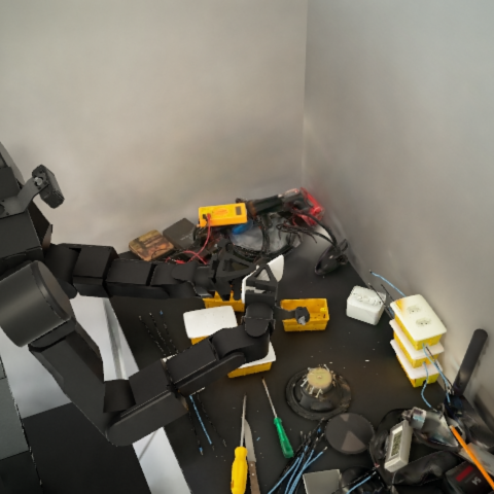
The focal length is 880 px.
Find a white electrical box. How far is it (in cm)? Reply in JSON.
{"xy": [358, 298], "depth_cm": 211.9}
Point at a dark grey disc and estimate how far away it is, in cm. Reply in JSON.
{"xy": [345, 442], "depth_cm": 187.3}
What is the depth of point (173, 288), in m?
2.002
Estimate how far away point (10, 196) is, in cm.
169.2
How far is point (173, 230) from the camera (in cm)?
233.2
